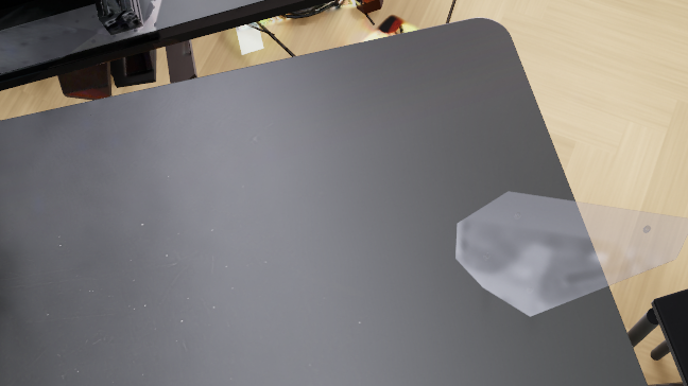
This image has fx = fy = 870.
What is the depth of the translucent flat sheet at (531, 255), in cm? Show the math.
True span ≈ 24.7 cm
Opposite edges: (456, 244), (643, 272)
Span in the image = sqrt((643 - 456)^2 + (272 - 244)^2) = 189 px
Depth = focal length * true span / span in the image = 870 * 24.7 / 189 = 113.7 cm
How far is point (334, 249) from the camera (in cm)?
117.8
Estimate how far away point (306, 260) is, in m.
1.175
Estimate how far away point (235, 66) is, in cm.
215.0
